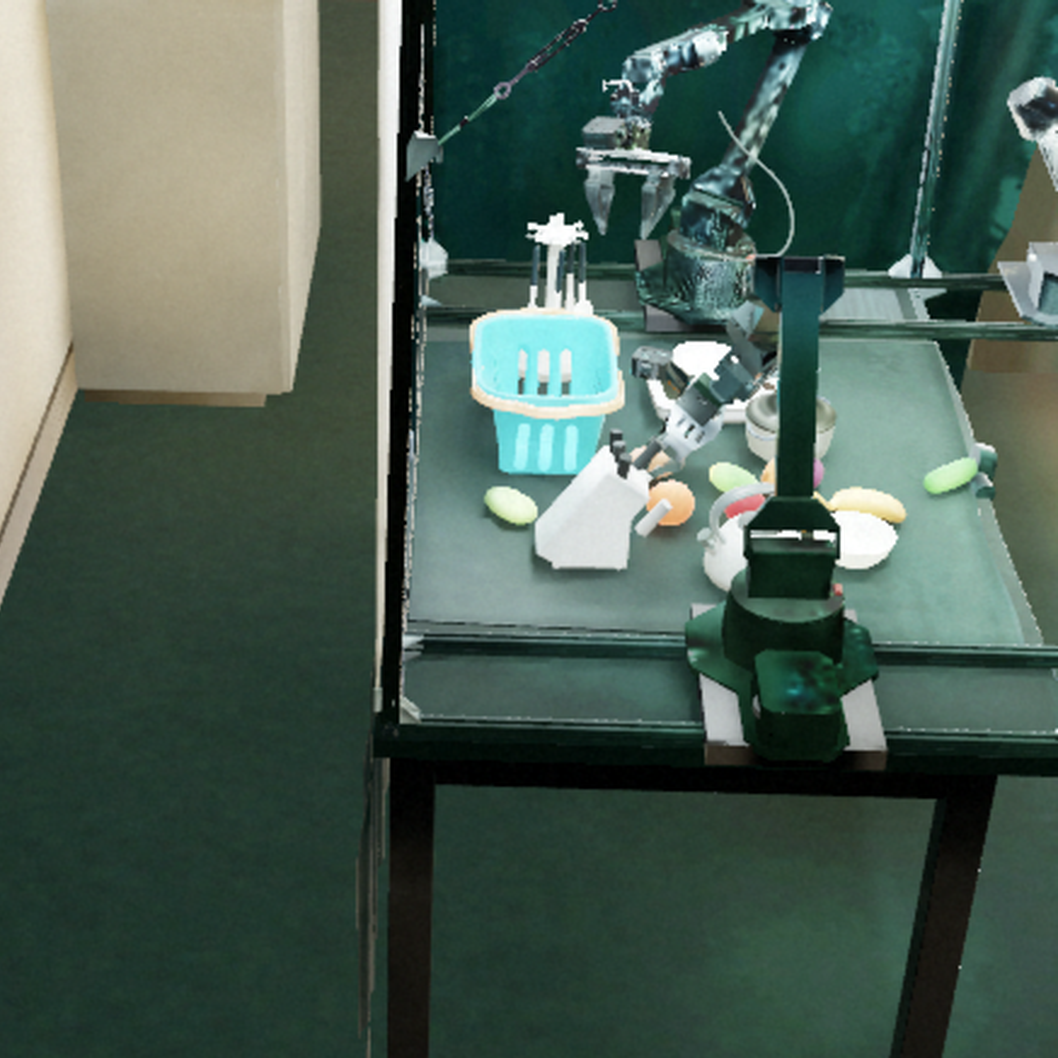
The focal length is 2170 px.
> How far is the white knife block located at x=565, y=531 from me, looking through this camera?
From the viewpoint of this photo, the white knife block located at x=565, y=531 is 2.57 meters away.
> How far is the white utensil stand located at x=555, y=226 from me, looking through this camera?
From the viewpoint of this photo, the white utensil stand located at x=555, y=226 is 2.96 meters away.
> How far is the blue basket located at x=531, y=441 from me, looking through this camera?
From the viewpoint of this photo, the blue basket located at x=531, y=441 is 2.76 meters away.
> For the blue basket located at x=531, y=441, is its width over 0.3 meters? (yes/no)
No
